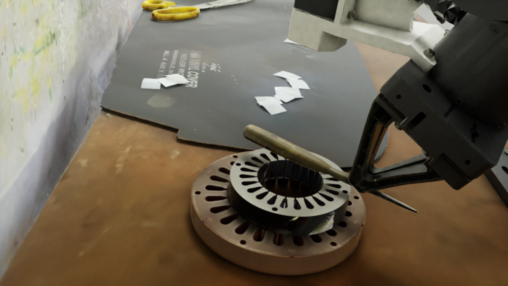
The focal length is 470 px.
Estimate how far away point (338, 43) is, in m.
0.288
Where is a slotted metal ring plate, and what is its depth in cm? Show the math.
Pixel: (267, 163)
Edge pixels: (229, 174), (341, 220)
Apparent size = √((341 - 229)² + (220 - 174)²) = 121 px
Actual size ≈ 8.4 cm
Depth = focal length × actual size / apparent size = 470 × 8.4 / 121 = 32.6 cm
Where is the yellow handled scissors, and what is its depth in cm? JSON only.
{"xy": [185, 11], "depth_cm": 79.0}
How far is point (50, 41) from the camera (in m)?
0.507
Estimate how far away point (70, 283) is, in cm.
28.4
